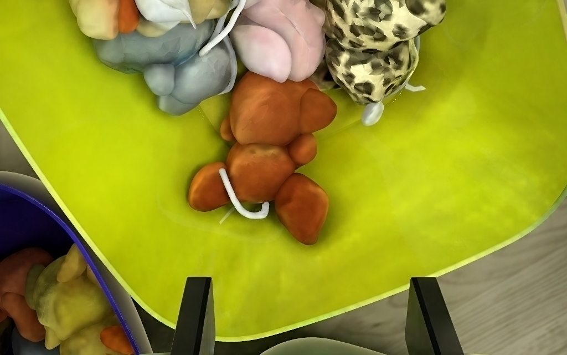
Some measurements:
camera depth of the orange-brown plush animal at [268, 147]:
11 inches
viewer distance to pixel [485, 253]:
10 inches
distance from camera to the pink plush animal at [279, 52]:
10 inches
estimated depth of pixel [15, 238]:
13 inches
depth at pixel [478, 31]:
10 inches
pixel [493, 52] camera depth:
10 inches
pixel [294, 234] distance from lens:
11 inches
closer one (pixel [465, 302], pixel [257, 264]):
pixel [257, 264]
